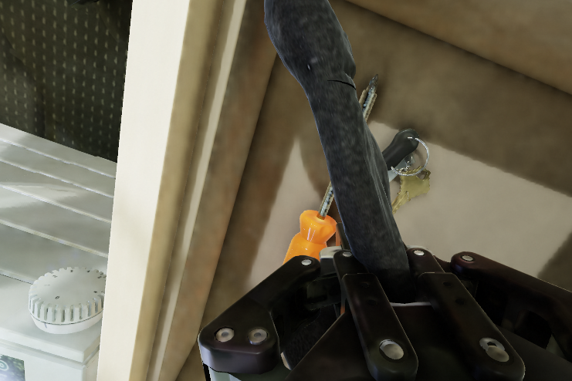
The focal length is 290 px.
To aim the arm at the keys at <399, 145>, jog it 3 centimeters to the right and 5 centimeters up.
Depth-wise, along the approach, the keys at <399, 145> lies in front of the fingers by 5 centimeters.
